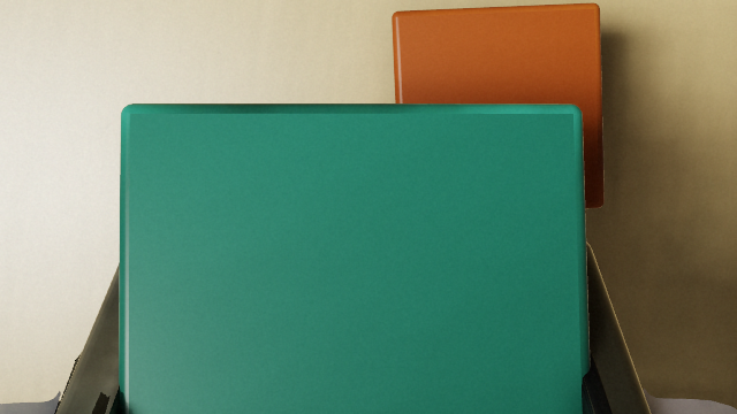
The distance from the camera to the spot at [302, 344] comes out to 88 mm.
The z-distance from the camera to the spot at [527, 18] is 155 mm.
The picture puts the spot at [175, 401] at a depth of 87 mm.
From the viewpoint of this photo, the spot at [342, 115] is 90 mm away.
The extra depth of the spot at [320, 81] over the spot at [437, 409] is 109 mm.
The camera is separated from the spot at [325, 119] by 90 mm.
